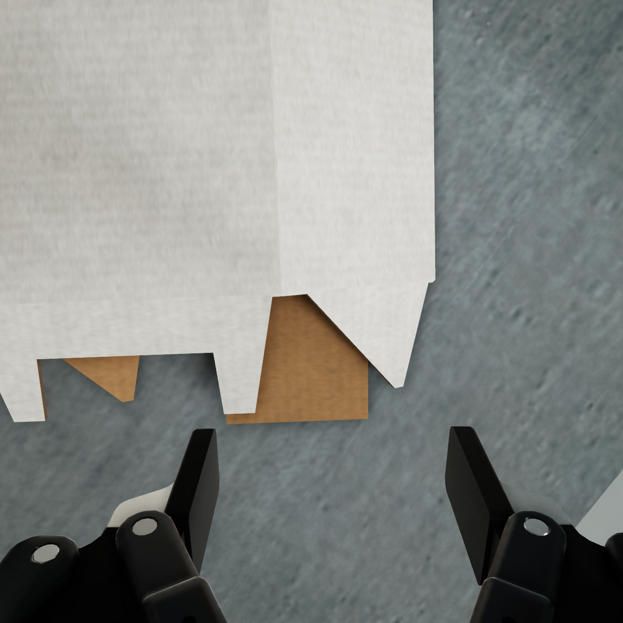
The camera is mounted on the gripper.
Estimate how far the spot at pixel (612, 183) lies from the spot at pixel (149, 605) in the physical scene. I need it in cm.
26.3

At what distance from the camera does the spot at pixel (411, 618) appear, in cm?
29.1

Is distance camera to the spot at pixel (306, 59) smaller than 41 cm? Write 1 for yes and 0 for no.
1

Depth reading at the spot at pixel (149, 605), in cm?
9.4

